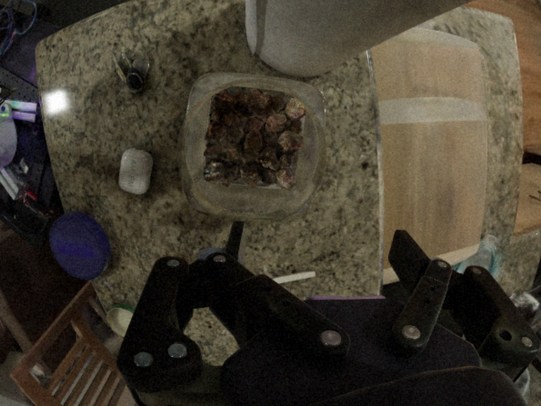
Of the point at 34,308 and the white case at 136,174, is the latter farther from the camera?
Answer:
No
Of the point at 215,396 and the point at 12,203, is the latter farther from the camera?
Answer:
Yes
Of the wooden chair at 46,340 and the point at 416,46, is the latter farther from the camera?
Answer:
No
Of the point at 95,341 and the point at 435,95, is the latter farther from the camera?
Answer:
No
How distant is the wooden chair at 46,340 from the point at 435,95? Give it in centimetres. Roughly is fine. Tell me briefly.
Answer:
Roughly 114 centimeters in a straight line.
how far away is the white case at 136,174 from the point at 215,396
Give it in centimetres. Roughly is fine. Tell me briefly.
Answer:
33 centimeters or so.
